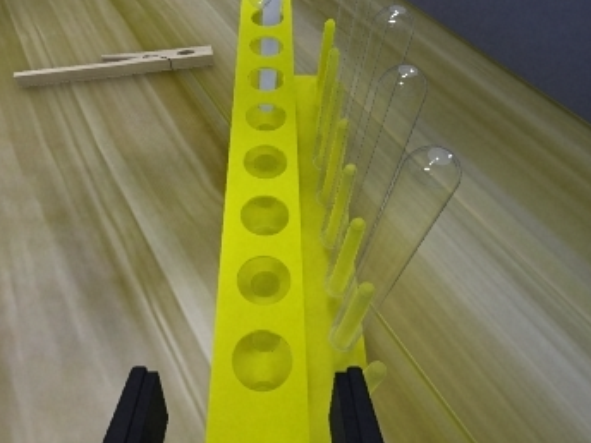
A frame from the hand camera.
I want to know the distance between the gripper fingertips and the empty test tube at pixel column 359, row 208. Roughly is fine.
9cm
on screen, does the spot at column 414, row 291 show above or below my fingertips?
Above
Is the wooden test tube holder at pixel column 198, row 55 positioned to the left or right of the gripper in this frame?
Left
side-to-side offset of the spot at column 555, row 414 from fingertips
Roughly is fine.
16cm right
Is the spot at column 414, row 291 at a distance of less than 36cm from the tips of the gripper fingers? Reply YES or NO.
YES
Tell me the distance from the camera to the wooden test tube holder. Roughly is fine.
38cm
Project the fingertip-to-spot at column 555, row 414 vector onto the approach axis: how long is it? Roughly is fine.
6cm
